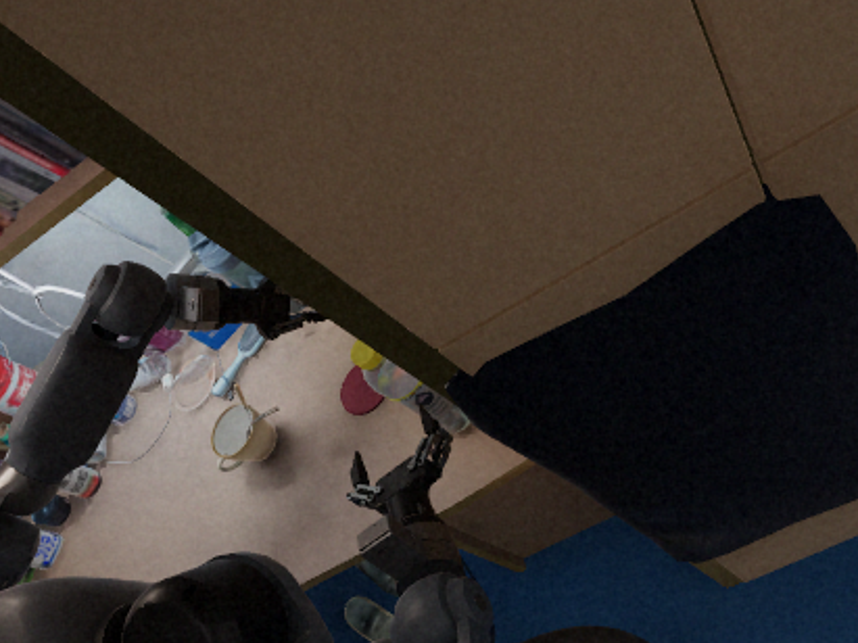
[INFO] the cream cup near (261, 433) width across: 10 cm
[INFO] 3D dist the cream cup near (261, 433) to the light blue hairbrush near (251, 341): 21 cm
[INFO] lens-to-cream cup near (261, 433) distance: 131 cm
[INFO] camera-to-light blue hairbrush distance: 145 cm
